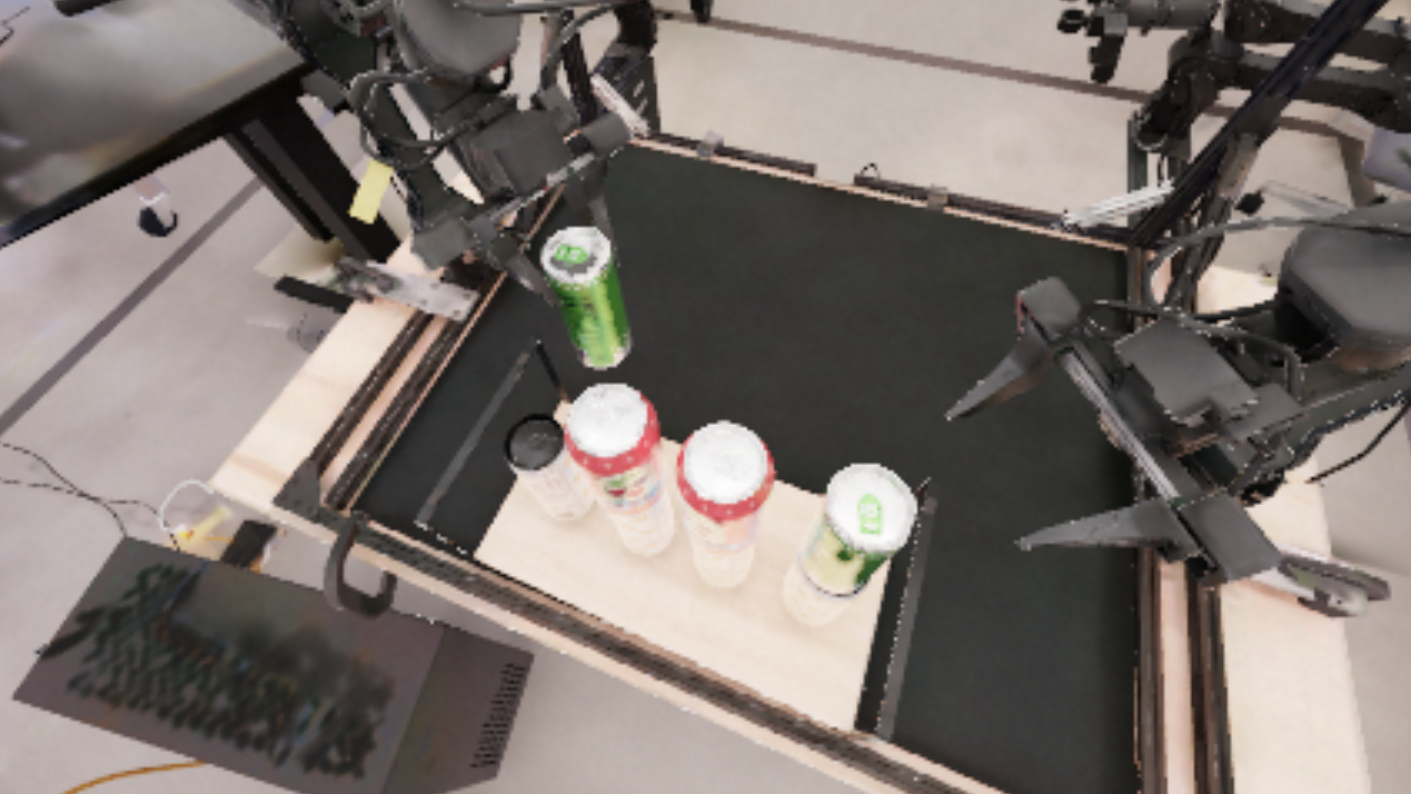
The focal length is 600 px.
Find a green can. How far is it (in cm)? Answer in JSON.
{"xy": [588, 305], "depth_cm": 46.6}
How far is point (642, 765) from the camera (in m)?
1.252
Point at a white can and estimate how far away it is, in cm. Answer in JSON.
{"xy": [812, 592], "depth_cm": 47.0}
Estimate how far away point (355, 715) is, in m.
0.843
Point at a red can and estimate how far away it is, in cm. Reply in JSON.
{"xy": [715, 482], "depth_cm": 38.5}
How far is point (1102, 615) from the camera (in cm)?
61.2
